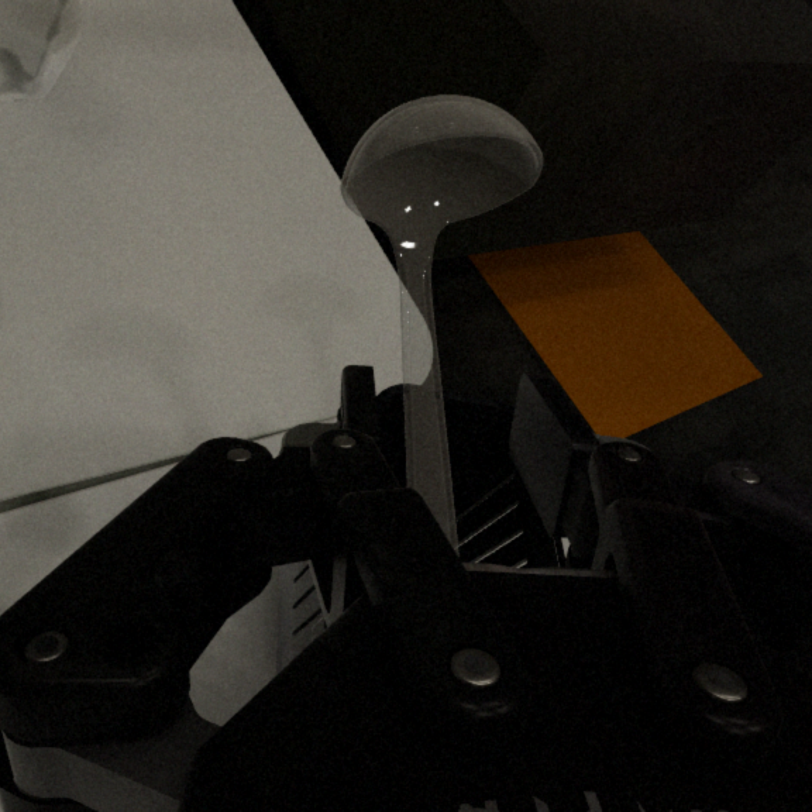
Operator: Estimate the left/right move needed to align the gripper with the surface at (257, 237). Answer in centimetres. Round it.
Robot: Left: 7 cm.
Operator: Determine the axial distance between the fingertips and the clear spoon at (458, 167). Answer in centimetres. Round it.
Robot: 8 cm.
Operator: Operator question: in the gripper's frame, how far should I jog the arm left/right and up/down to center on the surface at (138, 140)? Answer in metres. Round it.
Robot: Left: 0.15 m; up: 0.03 m.
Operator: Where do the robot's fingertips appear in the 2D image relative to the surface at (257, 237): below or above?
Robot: Below.
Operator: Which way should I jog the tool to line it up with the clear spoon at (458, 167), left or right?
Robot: Right.
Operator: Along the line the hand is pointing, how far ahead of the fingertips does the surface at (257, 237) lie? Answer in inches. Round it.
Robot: 10 in.
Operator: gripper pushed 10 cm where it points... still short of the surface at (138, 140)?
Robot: Yes.
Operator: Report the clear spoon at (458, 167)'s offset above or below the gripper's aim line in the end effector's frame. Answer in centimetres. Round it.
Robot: Up: 5 cm.
